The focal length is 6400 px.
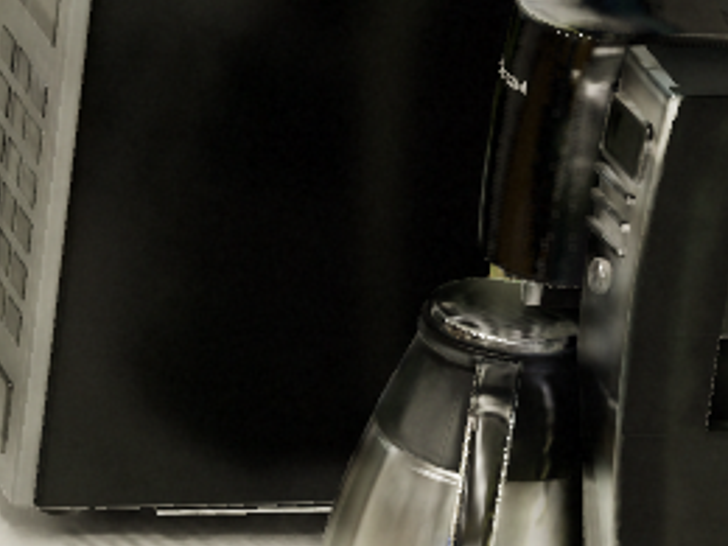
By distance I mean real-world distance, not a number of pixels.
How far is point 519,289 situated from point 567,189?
92mm

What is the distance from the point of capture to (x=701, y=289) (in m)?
2.992

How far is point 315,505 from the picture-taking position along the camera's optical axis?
10.873ft

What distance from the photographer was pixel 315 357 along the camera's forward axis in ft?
10.749

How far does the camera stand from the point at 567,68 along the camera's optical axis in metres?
3.015

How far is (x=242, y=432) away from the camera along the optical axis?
3281mm

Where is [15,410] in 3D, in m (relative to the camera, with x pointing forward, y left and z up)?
(3.252, 0.177, -0.070)

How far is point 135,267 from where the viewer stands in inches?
126.94

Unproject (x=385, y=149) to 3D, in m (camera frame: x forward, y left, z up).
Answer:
(3.241, -0.011, 0.062)

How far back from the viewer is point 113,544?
3288mm

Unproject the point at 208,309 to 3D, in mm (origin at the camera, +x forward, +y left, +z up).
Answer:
(3247, 79, -18)

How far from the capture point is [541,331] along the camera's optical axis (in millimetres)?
3066

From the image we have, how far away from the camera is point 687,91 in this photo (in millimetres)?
2957
